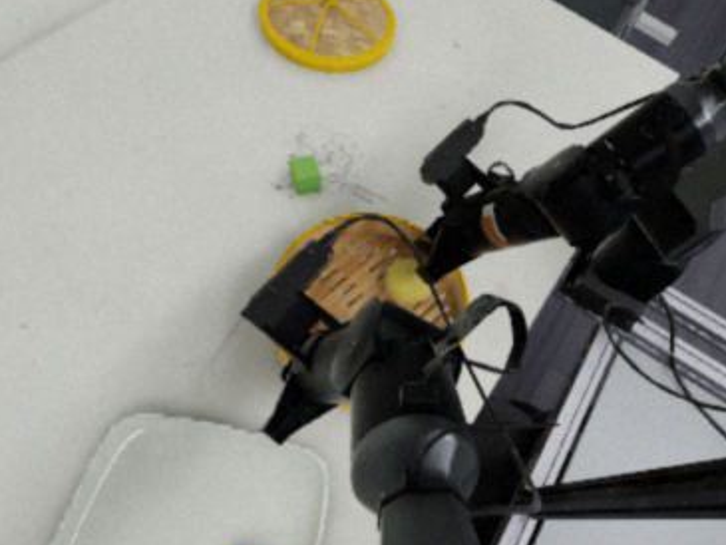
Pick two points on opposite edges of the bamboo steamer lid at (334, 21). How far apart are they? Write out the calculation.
Real size ≈ 21.6 cm
Edge pixels: (258, 21), (395, 21)
Size in the image = 395 - 258 = 137 px
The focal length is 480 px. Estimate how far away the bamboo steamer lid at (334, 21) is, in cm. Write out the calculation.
Distance from the camera = focal length * real size / size in the image = 480 * 21.6 / 137 = 75.7 cm
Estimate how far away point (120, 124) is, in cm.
64.6
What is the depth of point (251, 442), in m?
0.501
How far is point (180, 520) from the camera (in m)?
0.470
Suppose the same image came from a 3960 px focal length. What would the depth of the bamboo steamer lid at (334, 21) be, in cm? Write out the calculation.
Distance from the camera = focal length * real size / size in the image = 3960 * 21.6 / 137 = 624.4 cm
